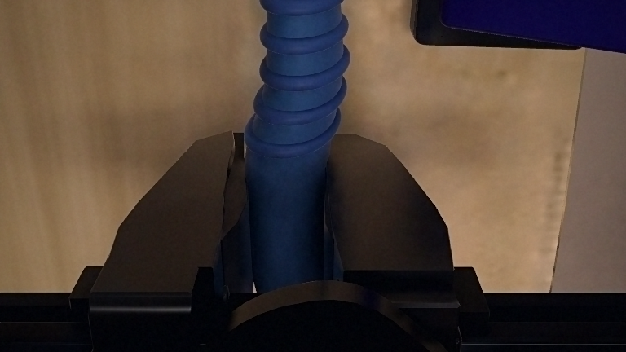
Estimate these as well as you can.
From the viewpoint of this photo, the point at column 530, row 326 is 8.8 cm away.
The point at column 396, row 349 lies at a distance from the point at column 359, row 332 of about 0.5 cm.
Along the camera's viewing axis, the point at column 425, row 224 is 9.3 cm out.
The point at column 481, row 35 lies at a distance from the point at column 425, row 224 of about 4.8 cm.
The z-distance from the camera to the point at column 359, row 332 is 7.3 cm.
